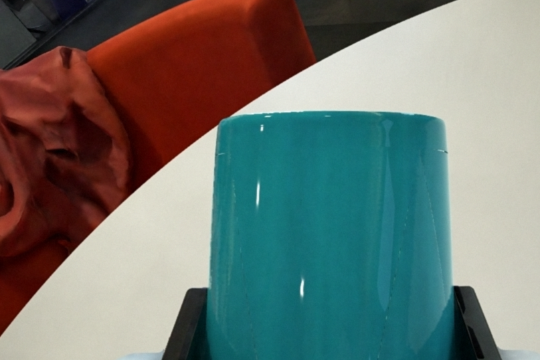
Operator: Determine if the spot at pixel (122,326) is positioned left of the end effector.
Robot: yes
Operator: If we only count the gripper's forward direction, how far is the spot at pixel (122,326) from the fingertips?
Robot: 25.7 cm
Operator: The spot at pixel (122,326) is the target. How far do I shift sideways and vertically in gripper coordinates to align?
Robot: left: 17.7 cm / down: 20.1 cm
